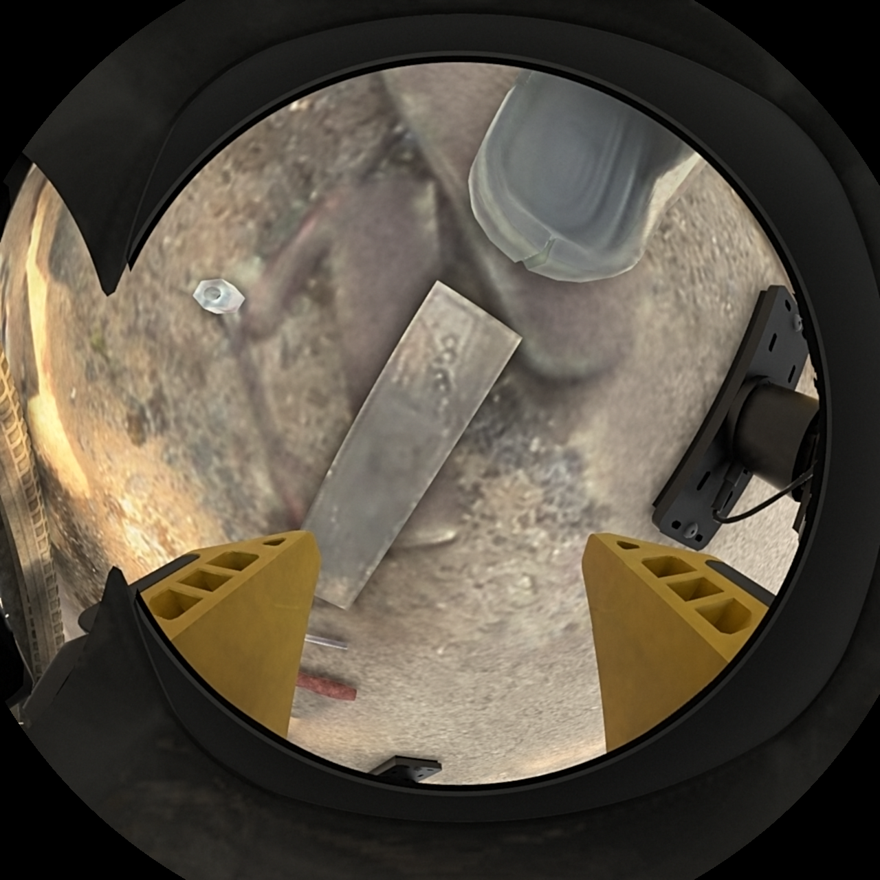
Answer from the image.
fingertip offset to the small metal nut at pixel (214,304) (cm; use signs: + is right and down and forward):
[-11.7, -6.8, +7.8]
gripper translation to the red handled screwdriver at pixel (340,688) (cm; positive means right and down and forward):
[-9.1, +23.3, +4.0]
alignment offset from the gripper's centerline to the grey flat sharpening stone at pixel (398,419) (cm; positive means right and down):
[-2.5, -0.6]
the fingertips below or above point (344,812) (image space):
above
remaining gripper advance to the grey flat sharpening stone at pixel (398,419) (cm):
7.6
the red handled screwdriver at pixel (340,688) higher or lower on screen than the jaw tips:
lower
